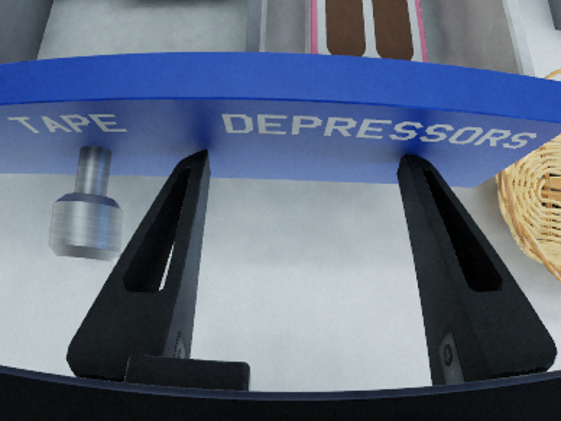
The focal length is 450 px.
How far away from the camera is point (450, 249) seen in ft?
0.298

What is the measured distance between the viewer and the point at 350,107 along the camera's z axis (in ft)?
0.309

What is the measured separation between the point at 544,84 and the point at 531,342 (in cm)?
6.3

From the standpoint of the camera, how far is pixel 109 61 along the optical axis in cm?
9.3

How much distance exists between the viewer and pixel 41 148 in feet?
0.405

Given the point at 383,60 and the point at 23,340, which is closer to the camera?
the point at 383,60

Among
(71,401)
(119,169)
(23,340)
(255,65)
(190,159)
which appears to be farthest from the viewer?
(23,340)

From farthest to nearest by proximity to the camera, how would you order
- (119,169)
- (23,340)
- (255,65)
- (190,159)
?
(23,340) > (119,169) > (190,159) > (255,65)

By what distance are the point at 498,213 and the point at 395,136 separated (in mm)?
154

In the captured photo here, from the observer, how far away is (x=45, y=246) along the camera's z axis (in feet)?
0.732

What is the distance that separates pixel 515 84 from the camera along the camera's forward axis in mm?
94

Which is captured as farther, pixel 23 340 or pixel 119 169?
pixel 23 340

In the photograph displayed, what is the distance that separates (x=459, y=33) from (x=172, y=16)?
10.9 cm

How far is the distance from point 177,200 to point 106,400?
6.8 centimetres

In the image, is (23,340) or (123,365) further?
(23,340)

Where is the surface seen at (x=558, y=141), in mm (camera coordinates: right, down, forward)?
(163, -40, 224)

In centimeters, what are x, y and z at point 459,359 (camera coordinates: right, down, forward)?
(3.4, 2.9, 7.8)

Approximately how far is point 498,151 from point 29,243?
0.232 m

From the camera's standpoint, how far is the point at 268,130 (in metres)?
0.109

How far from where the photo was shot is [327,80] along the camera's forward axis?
0.093m

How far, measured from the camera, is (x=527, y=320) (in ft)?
0.245

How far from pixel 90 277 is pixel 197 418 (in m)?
0.193

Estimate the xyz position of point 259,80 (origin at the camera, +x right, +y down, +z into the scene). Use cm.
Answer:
(-0.4, -2.8, 9.3)
